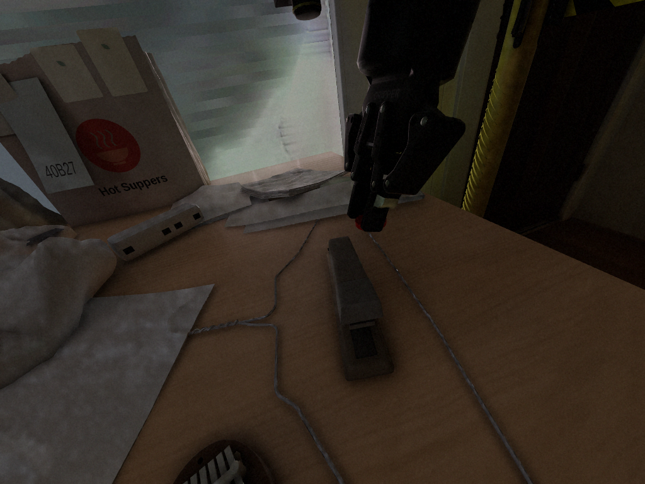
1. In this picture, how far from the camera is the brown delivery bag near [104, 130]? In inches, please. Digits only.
16.1
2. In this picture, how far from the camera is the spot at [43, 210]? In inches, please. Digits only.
19.2
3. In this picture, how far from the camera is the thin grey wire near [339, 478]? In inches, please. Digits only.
4.4
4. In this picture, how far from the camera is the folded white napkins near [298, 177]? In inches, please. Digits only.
19.5
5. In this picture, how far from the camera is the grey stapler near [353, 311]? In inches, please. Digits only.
5.1
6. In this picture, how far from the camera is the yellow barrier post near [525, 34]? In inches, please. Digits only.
18.3
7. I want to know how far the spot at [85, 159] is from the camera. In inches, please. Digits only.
16.7
